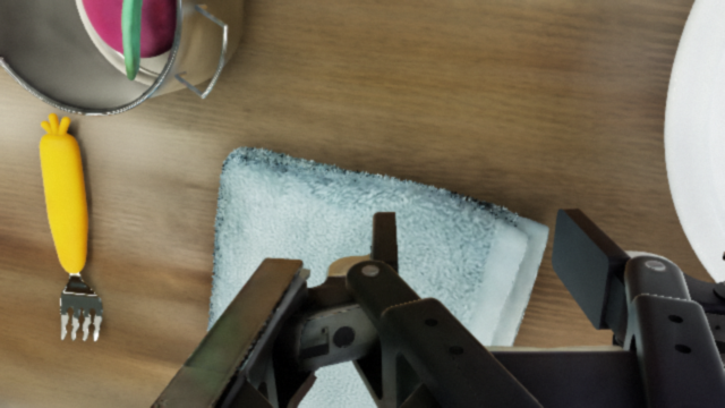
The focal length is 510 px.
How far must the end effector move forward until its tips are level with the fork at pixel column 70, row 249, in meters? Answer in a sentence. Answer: Along the gripper's pointing direction, the fork at pixel column 70, row 249 lies ahead of the fingertips by 0.114 meters.
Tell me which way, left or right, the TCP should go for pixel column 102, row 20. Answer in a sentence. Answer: To grasp pixel column 102, row 20, the jaws have to slide left.
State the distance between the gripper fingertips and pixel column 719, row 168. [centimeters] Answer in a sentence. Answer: From the fingertips, the distance to pixel column 719, row 168 comes to 12.0 centimeters.
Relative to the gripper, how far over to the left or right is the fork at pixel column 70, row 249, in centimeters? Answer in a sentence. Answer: For the fingers to line up with the fork at pixel column 70, row 249, the hand should shift 21.6 centimeters to the left.
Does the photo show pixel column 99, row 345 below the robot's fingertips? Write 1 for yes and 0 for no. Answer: 1.
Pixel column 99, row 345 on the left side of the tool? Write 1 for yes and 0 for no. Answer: 1
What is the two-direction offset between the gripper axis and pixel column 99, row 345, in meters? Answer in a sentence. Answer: The alignment correction needed for pixel column 99, row 345 in the end effector's frame is 0.221 meters to the left and 0.149 meters down.
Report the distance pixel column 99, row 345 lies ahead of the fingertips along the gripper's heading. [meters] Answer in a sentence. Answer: Along the tool axis, pixel column 99, row 345 sits beyond the tool tip by 0.127 meters.
